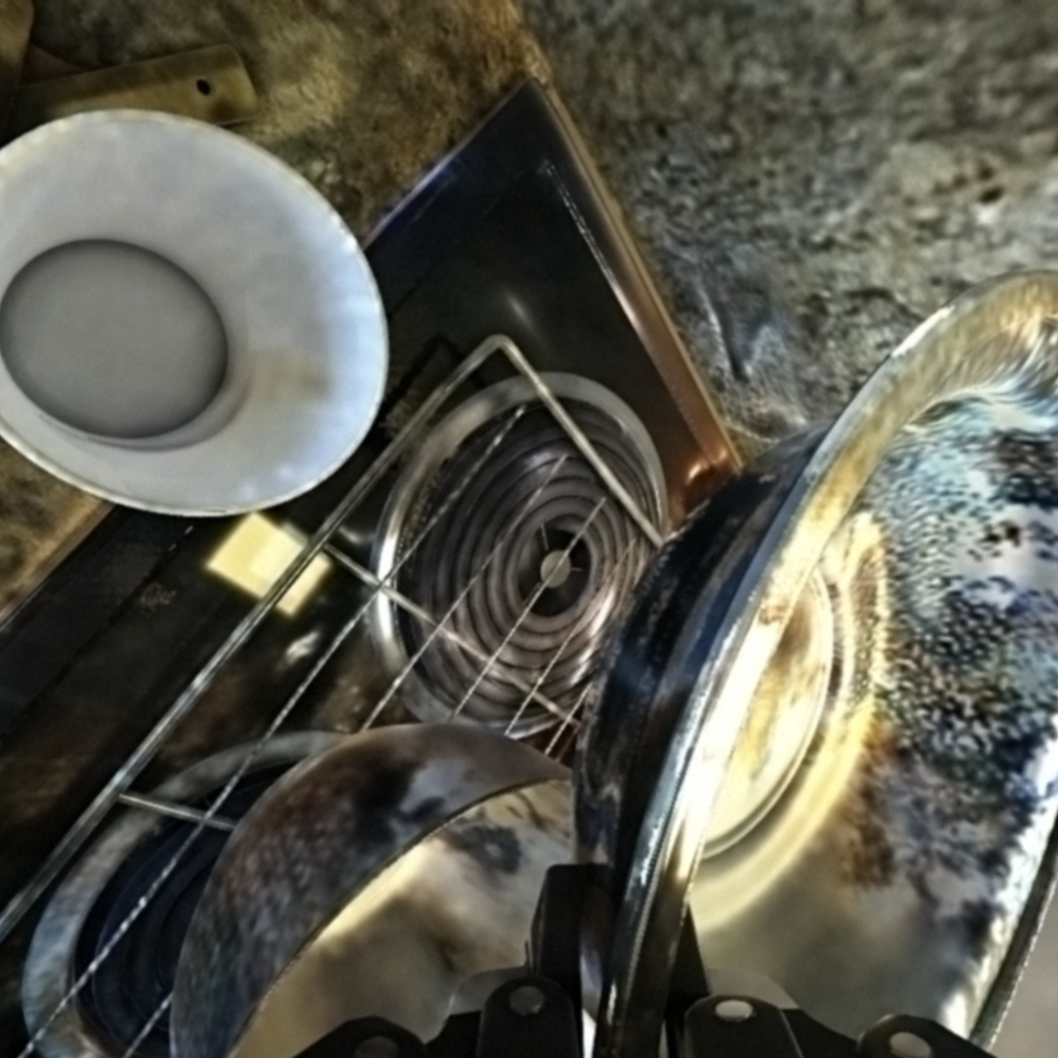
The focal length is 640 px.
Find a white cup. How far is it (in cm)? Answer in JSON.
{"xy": [100, 271], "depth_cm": 20.9}
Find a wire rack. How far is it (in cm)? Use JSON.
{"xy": [12, 911], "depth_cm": 23.7}
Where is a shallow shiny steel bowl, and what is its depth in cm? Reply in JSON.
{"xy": [820, 670], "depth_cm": 24.0}
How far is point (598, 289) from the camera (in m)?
0.385
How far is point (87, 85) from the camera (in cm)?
21.6
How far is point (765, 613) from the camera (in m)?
0.081
